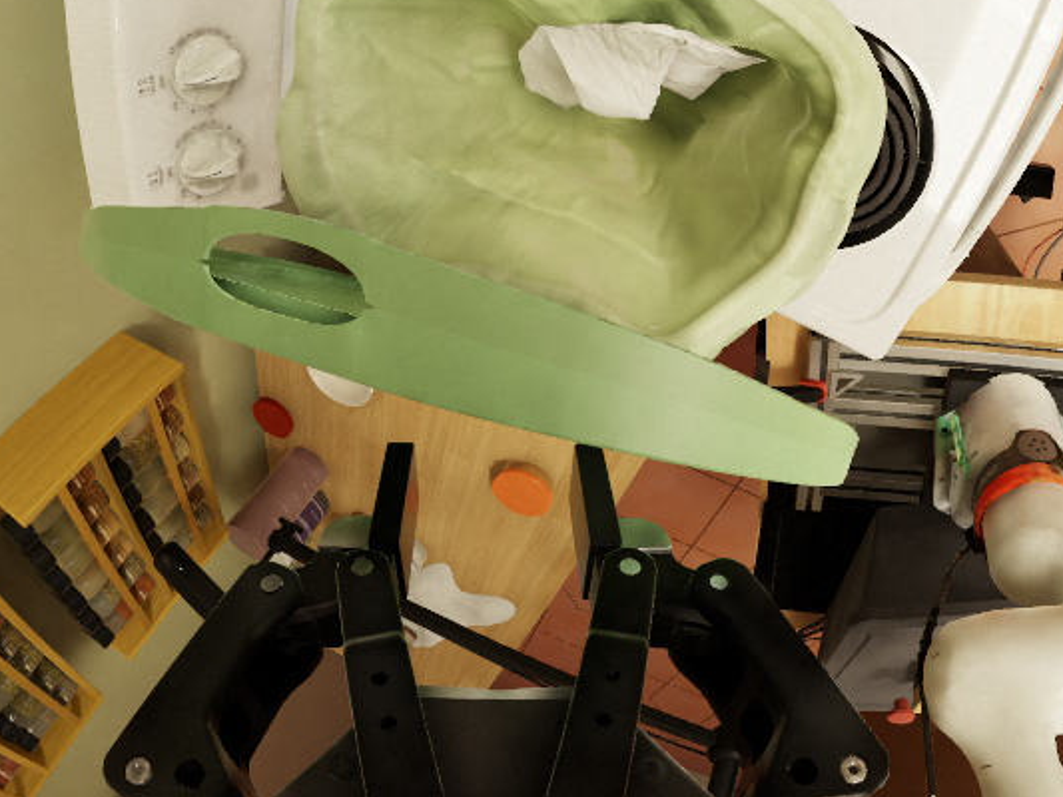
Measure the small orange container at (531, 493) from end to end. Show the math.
Physical size ≈ 7.5 cm
Edges: (496, 474), (552, 502)
Size in pixels = sqrt((552 - 496)^2 + (502 - 474)^2) = 63 px
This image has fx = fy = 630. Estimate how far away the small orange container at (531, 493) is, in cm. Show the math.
Depth = focal length * physical size / size in pixels = 630 * 7.5 / 63 = 75.0 cm
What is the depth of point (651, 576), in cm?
12.1
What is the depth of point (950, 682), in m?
0.361
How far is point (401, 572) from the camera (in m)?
0.138
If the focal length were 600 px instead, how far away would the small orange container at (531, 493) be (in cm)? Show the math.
Depth = focal length * physical size / size in pixels = 600 * 7.5 / 63 = 71.4 cm
